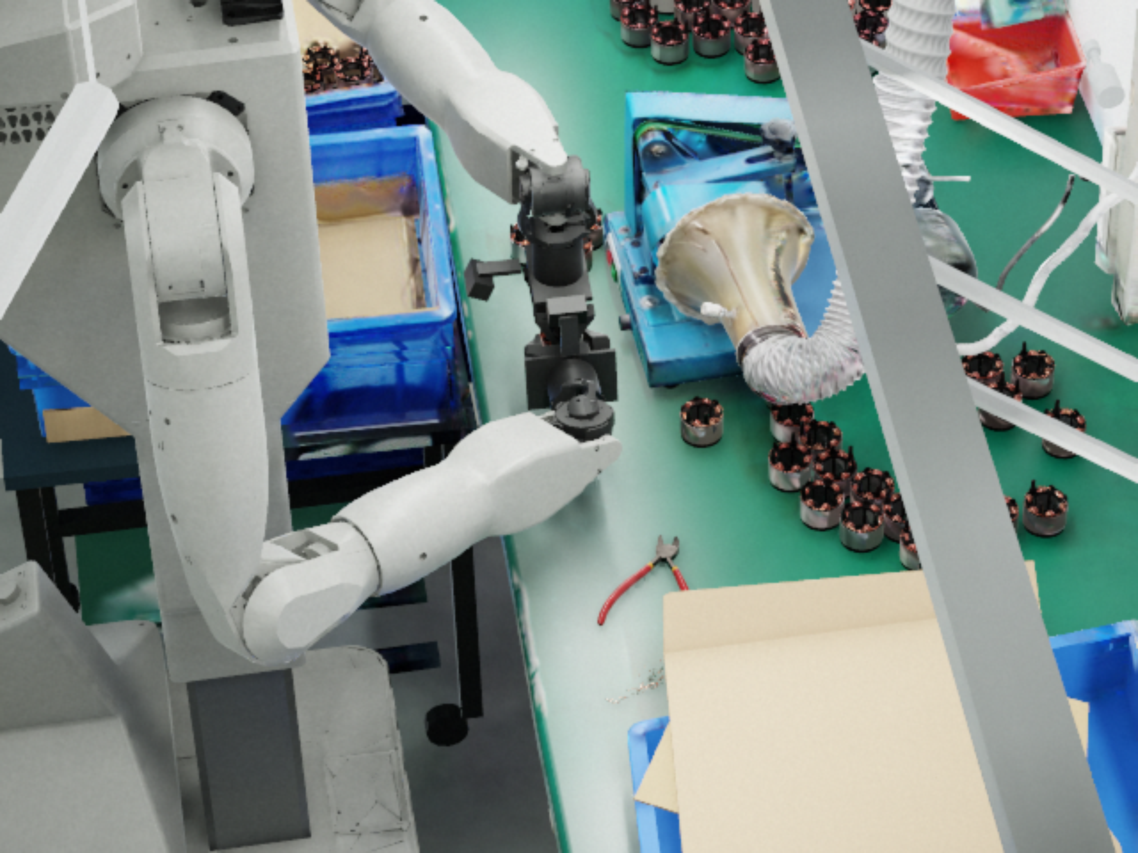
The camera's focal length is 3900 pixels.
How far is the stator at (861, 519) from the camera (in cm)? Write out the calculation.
Real size ~ 5.8 cm
Edge pixels: (861, 501), (861, 552)
Apparent size = 552 - 501 = 51 px
Distance from the camera = focal length * real size / apparent size = 3900 * 5.8 / 51 = 443.5 cm
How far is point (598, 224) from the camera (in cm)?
466.5
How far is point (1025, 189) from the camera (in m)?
4.74
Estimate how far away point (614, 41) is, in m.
4.98
